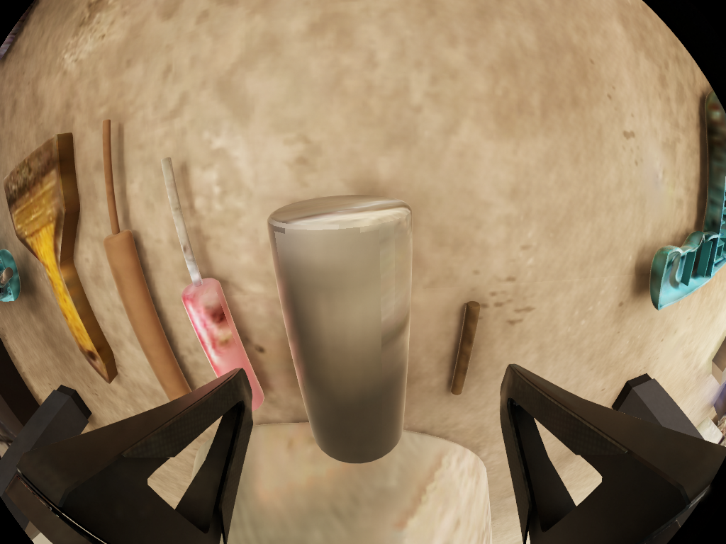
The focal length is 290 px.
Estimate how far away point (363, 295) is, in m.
0.089
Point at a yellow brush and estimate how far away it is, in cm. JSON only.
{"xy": [47, 204], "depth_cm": 10.4}
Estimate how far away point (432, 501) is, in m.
0.149
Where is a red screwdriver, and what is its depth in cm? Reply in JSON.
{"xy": [212, 338], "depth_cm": 13.1}
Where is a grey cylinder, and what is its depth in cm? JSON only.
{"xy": [354, 296], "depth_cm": 8.8}
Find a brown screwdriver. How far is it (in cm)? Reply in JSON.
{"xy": [130, 263], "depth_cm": 12.3}
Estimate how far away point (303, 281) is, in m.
0.088
